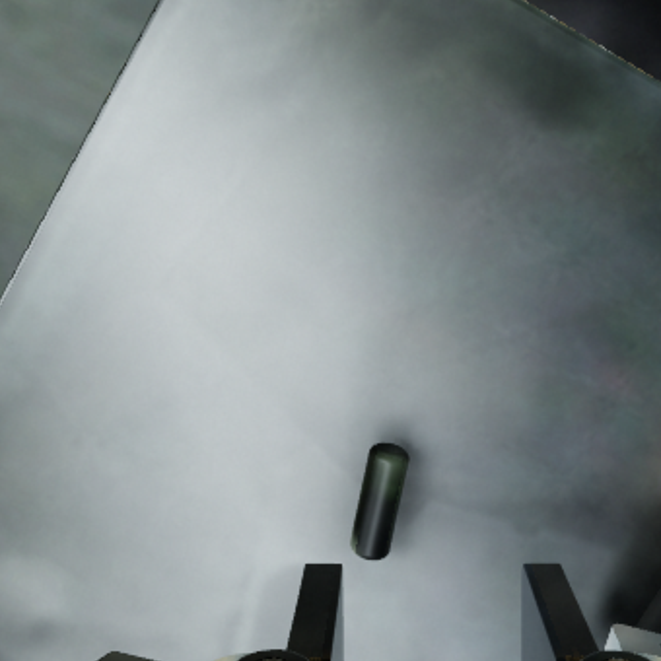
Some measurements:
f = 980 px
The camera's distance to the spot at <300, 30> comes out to 7.8 in.
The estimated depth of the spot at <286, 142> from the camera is 8.1 in.
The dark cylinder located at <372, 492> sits 8.4 in from the camera.
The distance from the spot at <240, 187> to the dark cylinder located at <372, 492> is 2.8 in.
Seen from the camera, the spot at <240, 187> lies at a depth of 8.2 in.
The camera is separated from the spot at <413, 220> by 8.2 in.
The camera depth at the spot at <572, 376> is 8.4 in.
